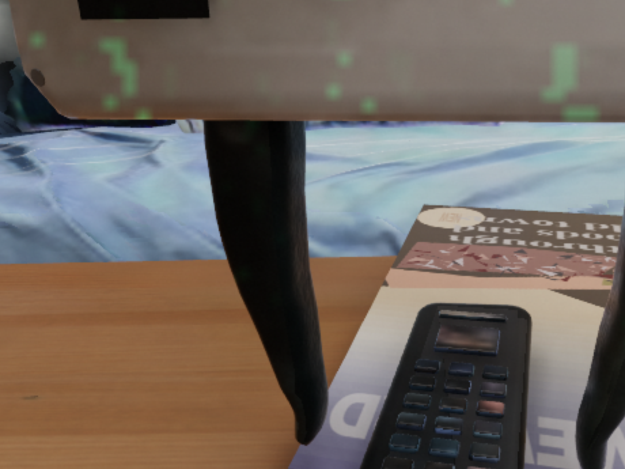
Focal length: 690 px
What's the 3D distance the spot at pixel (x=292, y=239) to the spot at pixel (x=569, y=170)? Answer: In the real scene, the spot at pixel (x=292, y=239) and the spot at pixel (x=569, y=170) are separated by 22.6 inches, point to point.
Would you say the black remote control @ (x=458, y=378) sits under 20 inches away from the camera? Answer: yes
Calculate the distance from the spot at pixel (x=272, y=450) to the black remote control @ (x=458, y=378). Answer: A string stretched from the spot at pixel (x=272, y=450) to the black remote control @ (x=458, y=378) would measure 2.9 inches.
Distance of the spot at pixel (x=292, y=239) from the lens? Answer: The spot at pixel (x=292, y=239) appears at a camera distance of 7.1 inches.
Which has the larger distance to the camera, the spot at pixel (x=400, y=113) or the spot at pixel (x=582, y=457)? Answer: Seen from the camera, of the spot at pixel (x=400, y=113) and the spot at pixel (x=582, y=457) the further one is the spot at pixel (x=582, y=457).
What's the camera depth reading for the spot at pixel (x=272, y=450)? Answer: The distance from the camera to the spot at pixel (x=272, y=450) is 9.7 inches.
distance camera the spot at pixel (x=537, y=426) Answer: The distance between the lens and the spot at pixel (x=537, y=426) is 8.6 inches.
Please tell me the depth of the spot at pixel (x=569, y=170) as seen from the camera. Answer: Looking through the camera, the spot at pixel (x=569, y=170) is about 27.0 inches away.
